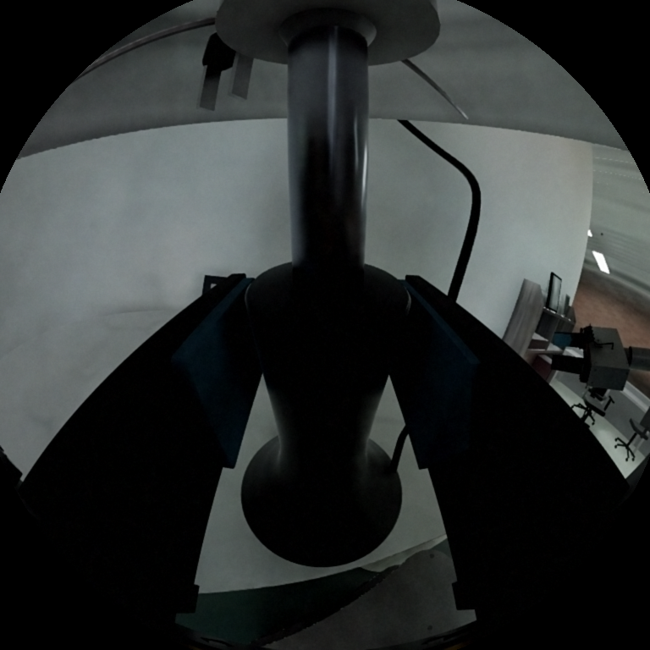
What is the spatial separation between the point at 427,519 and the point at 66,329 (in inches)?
27.83

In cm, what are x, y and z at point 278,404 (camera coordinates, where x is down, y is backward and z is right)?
(1.9, -5.4, -1.1)

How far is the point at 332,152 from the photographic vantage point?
0.098 feet

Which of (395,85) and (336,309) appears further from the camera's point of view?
(395,85)

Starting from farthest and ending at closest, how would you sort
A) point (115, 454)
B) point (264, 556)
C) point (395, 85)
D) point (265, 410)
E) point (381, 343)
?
1. point (265, 410)
2. point (264, 556)
3. point (395, 85)
4. point (381, 343)
5. point (115, 454)

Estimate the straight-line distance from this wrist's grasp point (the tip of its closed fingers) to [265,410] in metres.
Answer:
0.277

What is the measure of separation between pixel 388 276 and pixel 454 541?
57 mm

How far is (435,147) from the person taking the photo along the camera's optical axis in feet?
0.355

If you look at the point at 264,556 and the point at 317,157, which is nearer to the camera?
the point at 317,157

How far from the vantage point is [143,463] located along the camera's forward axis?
19 mm

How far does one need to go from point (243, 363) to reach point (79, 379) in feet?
1.322

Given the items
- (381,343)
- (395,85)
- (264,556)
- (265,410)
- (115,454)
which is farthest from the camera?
(265,410)

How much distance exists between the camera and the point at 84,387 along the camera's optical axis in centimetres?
21.9

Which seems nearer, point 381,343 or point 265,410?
point 381,343

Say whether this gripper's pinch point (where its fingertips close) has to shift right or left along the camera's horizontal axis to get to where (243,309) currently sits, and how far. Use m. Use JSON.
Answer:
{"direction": "left", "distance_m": 0.019}

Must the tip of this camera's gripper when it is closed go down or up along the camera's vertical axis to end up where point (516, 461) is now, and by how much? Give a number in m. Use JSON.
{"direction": "down", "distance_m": 0.016}

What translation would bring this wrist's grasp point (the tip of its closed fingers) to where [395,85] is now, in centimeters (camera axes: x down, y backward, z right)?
(-13.6, -1.7, 4.0)

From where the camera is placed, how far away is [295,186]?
1.37 inches

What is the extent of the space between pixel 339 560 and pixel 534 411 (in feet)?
0.443

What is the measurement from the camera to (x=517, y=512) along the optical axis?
0.051 feet

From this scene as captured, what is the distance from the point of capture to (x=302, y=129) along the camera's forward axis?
0.029 metres

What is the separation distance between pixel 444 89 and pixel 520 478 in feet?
0.525

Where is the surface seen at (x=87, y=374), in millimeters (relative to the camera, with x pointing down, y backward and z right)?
(77, -242, -371)

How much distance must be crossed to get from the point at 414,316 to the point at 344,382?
22mm

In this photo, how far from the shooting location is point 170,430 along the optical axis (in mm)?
26

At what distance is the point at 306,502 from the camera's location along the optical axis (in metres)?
0.083

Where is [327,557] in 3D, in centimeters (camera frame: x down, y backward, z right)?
(12.1, -8.4, 0.1)
